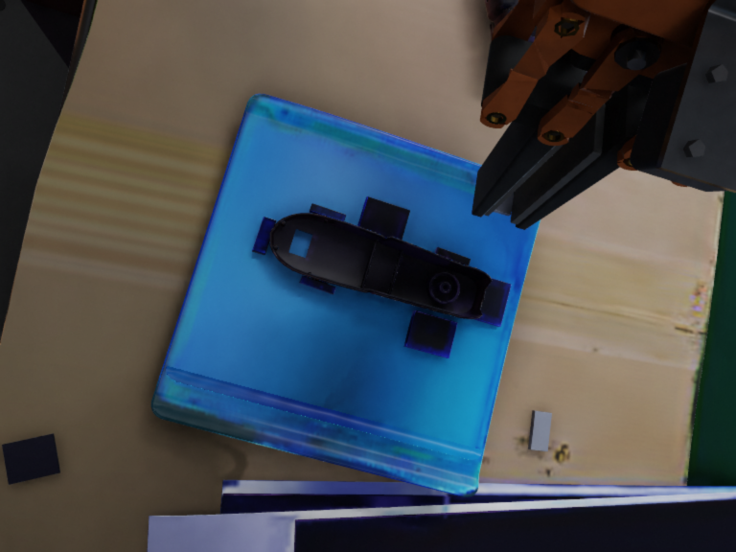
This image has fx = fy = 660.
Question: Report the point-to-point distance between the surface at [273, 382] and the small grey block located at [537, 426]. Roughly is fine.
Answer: 14 cm

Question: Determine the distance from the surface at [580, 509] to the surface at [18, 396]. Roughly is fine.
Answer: 28 cm

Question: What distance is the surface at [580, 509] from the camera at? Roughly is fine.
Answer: 34 cm

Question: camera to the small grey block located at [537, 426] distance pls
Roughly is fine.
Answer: 34 cm

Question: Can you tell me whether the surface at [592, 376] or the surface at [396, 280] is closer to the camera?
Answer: the surface at [396, 280]

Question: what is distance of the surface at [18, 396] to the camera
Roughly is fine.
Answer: 29 cm

